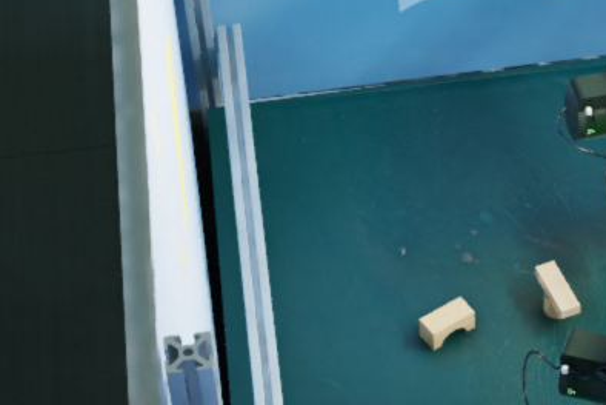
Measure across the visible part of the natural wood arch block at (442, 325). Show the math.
True size ≈ 6.5 cm
Opposite edges: (422, 337), (471, 309)
Size in the image = √((471 − 422)² + (337 − 309)²) = 56 px
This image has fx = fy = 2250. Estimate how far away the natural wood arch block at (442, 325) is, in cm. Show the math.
Distance = focal length × true size / size in the image = 2250 × 6.5 / 56 = 261.2 cm
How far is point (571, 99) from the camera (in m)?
2.52
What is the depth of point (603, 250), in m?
2.68
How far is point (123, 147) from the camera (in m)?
1.60
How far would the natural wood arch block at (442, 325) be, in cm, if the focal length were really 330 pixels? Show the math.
Distance = focal length × true size / size in the image = 330 × 6.5 / 56 = 38.3 cm
